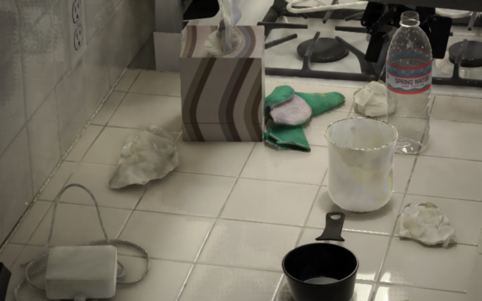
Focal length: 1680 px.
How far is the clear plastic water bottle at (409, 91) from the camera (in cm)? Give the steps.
Physical span ≈ 19.6 cm
Edges: (409, 11), (409, 153)
Span in pixels = 153 - 11 = 142 px
Depth = focal length * physical span / span in pixels = 1680 * 19.6 / 142 = 231.9 cm
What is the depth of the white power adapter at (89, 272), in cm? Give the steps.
Physical span ≈ 8.2 cm
Edges: (45, 274), (116, 272)
Span in pixels = sqrt((116 - 45)^2 + (274 - 272)^2) = 71 px
Depth = focal length * physical span / span in pixels = 1680 * 8.2 / 71 = 194.0 cm
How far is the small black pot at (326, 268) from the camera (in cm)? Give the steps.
Physical span ≈ 8.4 cm
Edges: (283, 271), (357, 271)
Span in pixels = 357 - 283 = 74 px
Depth = focal length * physical span / span in pixels = 1680 * 8.4 / 74 = 190.7 cm
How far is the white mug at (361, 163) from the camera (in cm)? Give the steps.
Physical span ≈ 12.6 cm
Edges: (361, 117), (361, 213)
Span in pixels = 213 - 117 = 96 px
Depth = focal length * physical span / span in pixels = 1680 * 12.6 / 96 = 220.5 cm
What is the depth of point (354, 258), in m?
1.957
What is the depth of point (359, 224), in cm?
210.7
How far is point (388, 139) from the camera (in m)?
2.130
